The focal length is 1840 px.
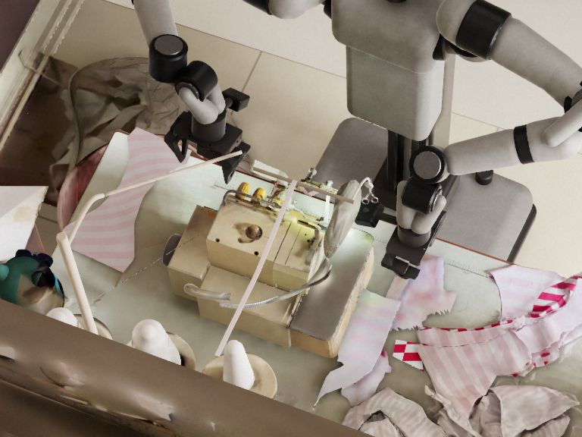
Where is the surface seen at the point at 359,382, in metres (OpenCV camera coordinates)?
(0.121, 0.288, 3.227)

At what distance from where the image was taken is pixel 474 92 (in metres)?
4.38

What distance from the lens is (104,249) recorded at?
3376 millimetres

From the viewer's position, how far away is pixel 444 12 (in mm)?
3019

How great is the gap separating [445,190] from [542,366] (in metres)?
0.79

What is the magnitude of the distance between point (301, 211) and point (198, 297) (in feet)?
0.83

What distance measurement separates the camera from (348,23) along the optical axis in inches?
124.59

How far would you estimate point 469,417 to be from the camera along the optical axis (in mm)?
3194

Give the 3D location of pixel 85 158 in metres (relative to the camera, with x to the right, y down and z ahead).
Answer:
(-0.412, -0.119, 3.674)

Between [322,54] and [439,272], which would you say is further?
[322,54]

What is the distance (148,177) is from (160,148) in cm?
6.6

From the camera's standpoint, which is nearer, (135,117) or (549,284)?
(549,284)

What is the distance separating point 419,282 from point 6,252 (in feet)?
2.51

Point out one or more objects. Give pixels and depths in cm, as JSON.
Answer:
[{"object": "thread stand", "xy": [89, 323], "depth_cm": 292.2}, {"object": "crumpled beige cloth", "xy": [514, 403], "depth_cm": 318.1}]

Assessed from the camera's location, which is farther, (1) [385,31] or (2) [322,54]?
(2) [322,54]

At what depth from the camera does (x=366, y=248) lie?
10.688 ft

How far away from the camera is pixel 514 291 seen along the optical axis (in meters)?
3.31

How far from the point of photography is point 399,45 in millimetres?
3147
